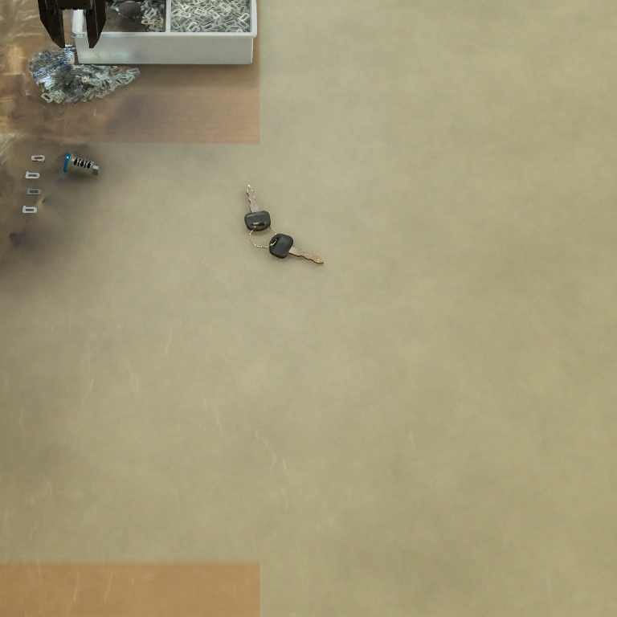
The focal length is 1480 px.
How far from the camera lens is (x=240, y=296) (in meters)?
1.20

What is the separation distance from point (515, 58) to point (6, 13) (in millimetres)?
467

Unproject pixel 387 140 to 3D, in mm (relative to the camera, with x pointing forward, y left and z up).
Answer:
(1295, -69, 148)

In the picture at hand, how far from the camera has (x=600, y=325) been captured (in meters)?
1.20

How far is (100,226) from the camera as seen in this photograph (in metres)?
1.24

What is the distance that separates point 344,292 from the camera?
1.21 metres

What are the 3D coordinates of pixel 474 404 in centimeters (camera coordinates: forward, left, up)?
(116.1, -13.0, -7.5)

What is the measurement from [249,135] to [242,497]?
344 millimetres

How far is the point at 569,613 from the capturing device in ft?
3.53

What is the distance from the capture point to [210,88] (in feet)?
4.32

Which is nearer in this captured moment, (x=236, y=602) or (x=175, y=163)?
(x=236, y=602)

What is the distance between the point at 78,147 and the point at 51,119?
0.04 metres

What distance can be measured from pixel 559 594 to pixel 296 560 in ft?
0.64

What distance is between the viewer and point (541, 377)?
117.6 centimetres

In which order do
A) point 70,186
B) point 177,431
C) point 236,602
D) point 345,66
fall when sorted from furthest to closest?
point 345,66
point 70,186
point 177,431
point 236,602

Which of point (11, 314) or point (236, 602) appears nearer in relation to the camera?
point (236, 602)

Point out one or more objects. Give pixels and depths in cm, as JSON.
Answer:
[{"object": "wafers", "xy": [195, 20], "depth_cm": 133.5}]

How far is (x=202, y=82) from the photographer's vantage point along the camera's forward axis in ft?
4.33
